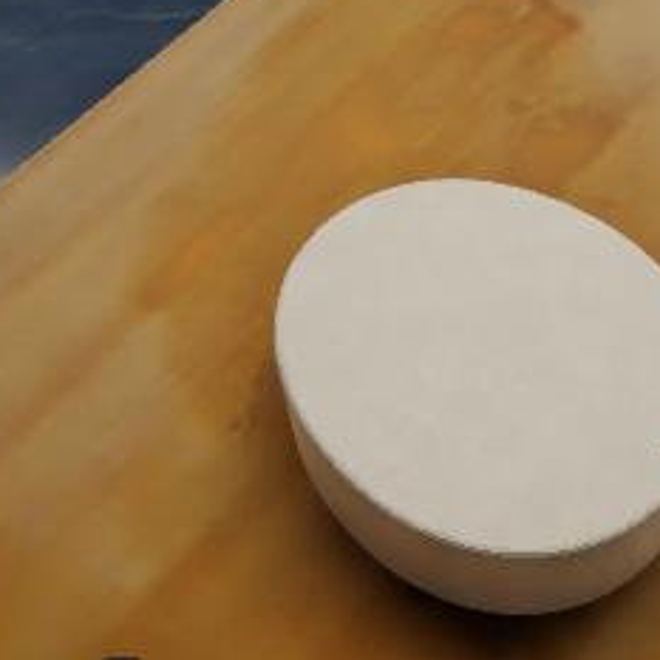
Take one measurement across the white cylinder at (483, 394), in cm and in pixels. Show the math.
Real size ~ 6.1 cm
Edges: (426, 591), (542, 196)
Apparent size = sqrt((542 - 426)**2 + (591 - 196)**2) = 412 px
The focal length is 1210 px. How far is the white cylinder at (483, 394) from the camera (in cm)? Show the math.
Distance = focal length * real size / apparent size = 1210 * 6.1 / 412 = 17.9 cm
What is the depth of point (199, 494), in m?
0.18
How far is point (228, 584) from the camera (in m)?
0.17
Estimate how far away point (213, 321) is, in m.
0.20
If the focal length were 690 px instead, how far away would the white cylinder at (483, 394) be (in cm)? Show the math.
Distance = focal length * real size / apparent size = 690 * 6.1 / 412 = 10.2 cm
